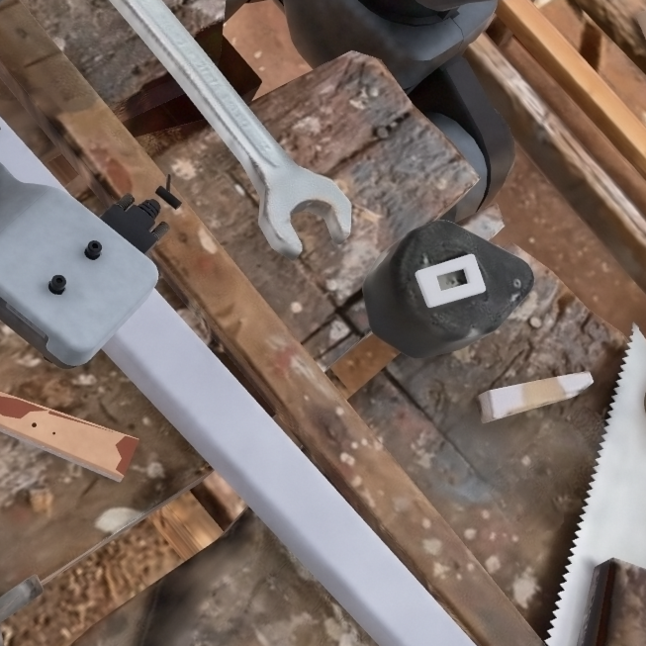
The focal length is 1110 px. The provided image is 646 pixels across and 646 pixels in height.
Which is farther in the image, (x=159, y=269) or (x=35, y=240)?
(x=159, y=269)

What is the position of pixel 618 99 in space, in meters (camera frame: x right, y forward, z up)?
(0.323, 1.210, 0.244)

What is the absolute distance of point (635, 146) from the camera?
1.189 meters

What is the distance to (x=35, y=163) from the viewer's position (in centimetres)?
55.0

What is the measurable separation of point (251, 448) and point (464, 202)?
315 mm

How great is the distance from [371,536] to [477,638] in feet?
0.249

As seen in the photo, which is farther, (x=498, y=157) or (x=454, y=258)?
(x=498, y=157)

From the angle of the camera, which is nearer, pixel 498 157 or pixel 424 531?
pixel 424 531

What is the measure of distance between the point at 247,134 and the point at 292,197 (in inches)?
1.74

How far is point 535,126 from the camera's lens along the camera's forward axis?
3.846 feet

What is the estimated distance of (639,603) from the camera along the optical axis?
57.9 cm

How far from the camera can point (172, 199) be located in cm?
43.8

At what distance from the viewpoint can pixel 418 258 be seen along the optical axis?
0.595 m

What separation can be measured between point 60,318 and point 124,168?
8.23 inches

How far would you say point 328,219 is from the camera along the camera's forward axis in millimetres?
623

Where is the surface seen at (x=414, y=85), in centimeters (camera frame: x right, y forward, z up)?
(6.5, 78.4, 16.9)

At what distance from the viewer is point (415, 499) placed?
57.6cm
